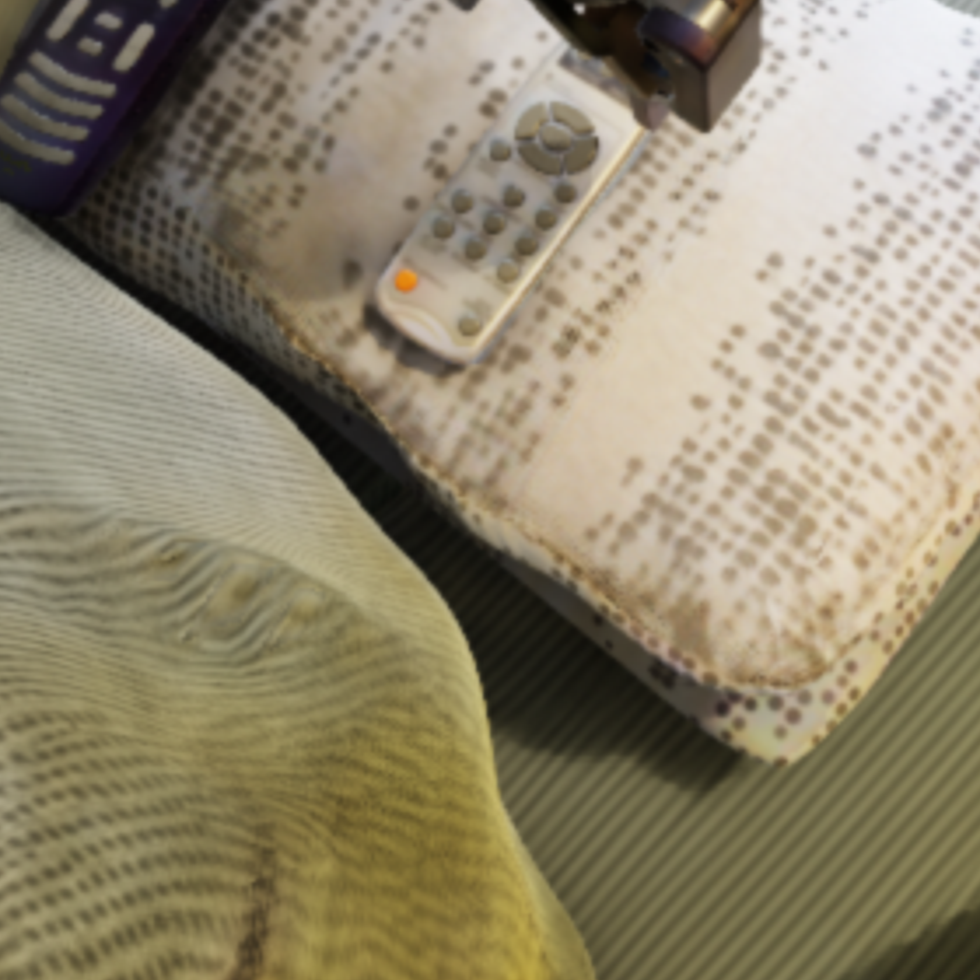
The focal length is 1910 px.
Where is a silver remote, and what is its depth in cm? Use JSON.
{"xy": [467, 250], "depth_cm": 62.5}
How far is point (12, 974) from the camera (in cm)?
31.9
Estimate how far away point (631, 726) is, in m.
0.721
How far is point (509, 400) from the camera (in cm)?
62.6
